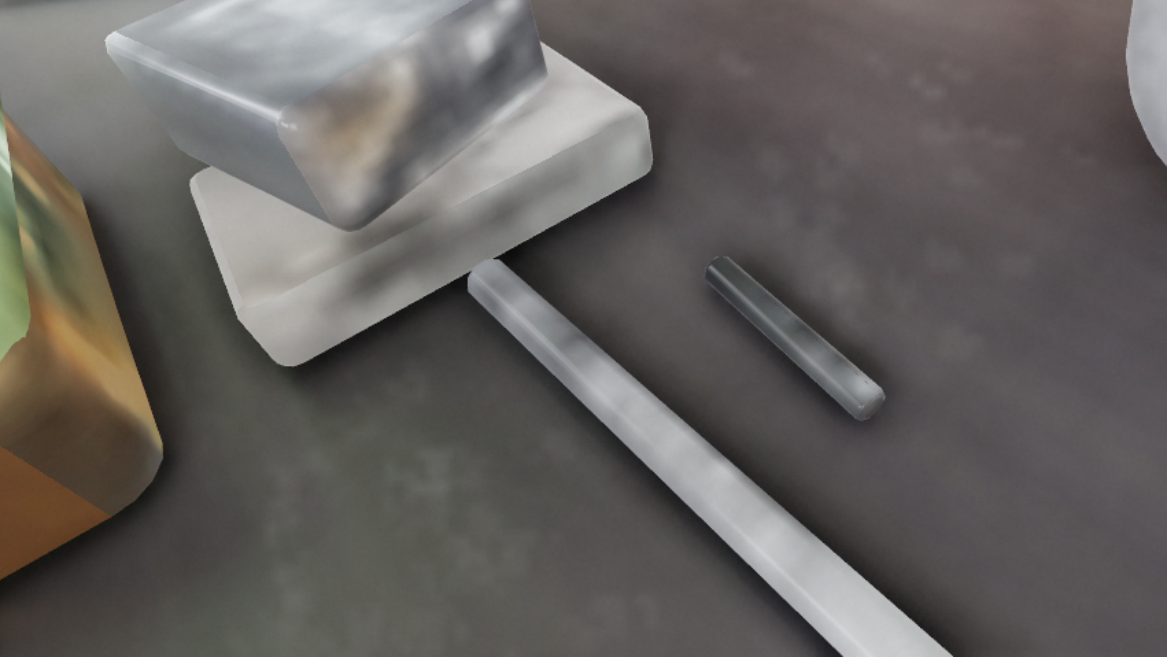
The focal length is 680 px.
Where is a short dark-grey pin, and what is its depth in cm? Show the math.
Pixel: (731, 287)
Edge pixels: (710, 261), (877, 411)
Size in pixels = √((877 - 710)² + (411 - 261)²) = 224 px
Real size ≈ 2.9 cm
Distance from the camera = focal length · real size / size in pixels = 680 · 2.9 / 224 = 8.8 cm
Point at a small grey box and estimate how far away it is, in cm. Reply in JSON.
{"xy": [395, 51], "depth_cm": 8.9}
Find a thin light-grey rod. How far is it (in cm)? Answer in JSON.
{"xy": [627, 409], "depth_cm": 7.6}
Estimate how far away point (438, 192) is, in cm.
9.8
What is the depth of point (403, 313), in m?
0.099
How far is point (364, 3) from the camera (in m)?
0.099
